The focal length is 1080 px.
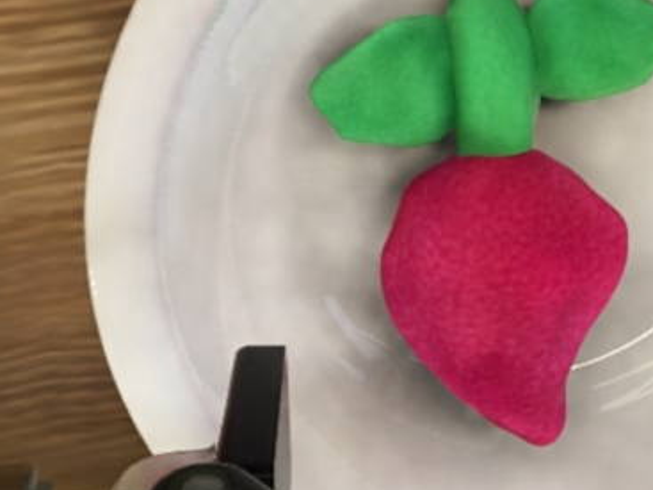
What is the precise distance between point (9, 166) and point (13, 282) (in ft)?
0.107

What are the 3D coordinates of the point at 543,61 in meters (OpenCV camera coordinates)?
(0.054, -0.045, 0.269)

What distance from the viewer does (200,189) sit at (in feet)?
0.837

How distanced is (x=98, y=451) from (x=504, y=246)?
14.1cm

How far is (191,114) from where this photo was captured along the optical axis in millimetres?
236

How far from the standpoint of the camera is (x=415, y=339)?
0.274 metres

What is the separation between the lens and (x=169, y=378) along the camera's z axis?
0.774 ft

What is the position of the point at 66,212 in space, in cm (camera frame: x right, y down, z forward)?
(-7.0, -0.8, 29.6)

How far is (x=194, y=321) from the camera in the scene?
0.250 m

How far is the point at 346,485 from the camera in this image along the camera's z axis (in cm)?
27.3

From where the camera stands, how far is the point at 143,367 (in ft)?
0.764

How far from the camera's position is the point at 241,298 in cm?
27.4

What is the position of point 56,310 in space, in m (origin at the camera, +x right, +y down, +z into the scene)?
(-0.075, 0.019, 0.305)

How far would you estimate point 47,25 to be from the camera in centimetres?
28.1
